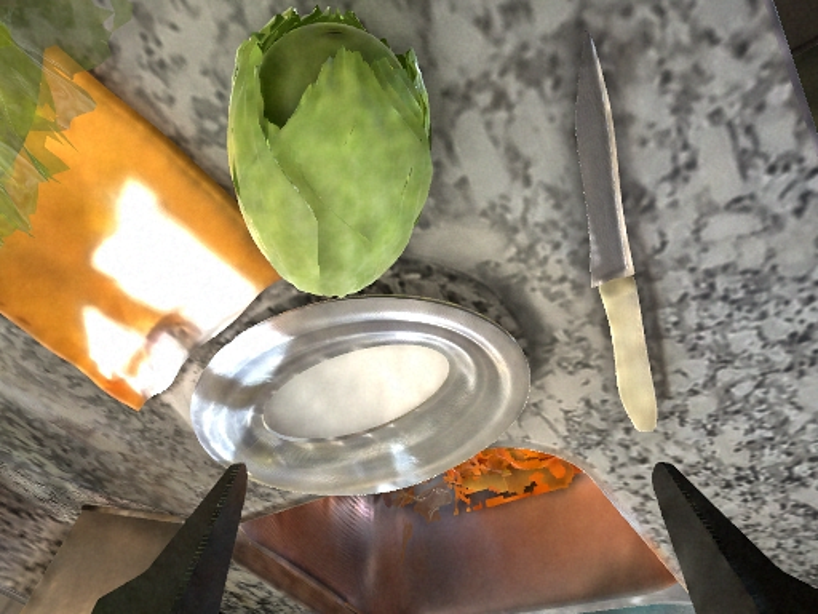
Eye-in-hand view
Q: Ignoring left-right and up-down, how far ahead of the fingers along the gripper's pointing direction is the small knife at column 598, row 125 in centimeters?
A: 11.3 centimeters
Q: I need the distance from the fingertips to the oval steel tray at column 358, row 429. Report lengths in centimeters.
A: 22.1 centimeters
Q: How far left or right of the fingertips is the small knife in centimeters?
A: right: 5.8 centimeters
Q: which way to nudge the arm for the point at column 87, row 594, left or right
A: left
Q: For alignment with the point at column 226, row 414, what lateral step should the arm take in centimeters?
A: left: 12.0 centimeters
Q: In this picture, the point at column 304, row 250 is left of the gripper or right?
A: left
